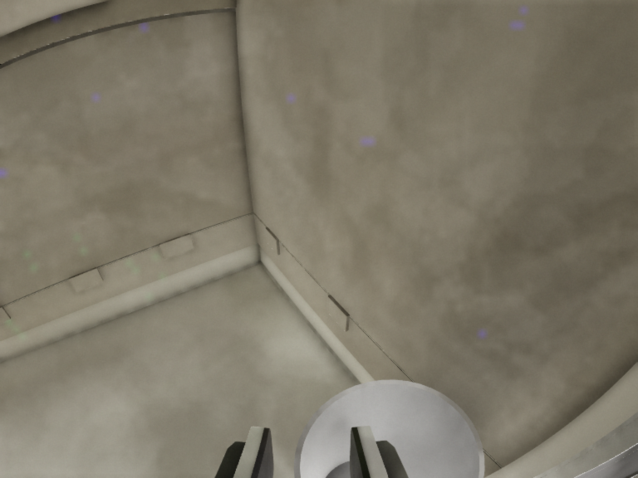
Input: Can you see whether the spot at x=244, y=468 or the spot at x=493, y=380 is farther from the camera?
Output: spot at x=493, y=380
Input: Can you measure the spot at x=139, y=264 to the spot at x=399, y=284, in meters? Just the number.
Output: 0.22
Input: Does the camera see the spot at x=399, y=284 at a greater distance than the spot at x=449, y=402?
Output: Yes.
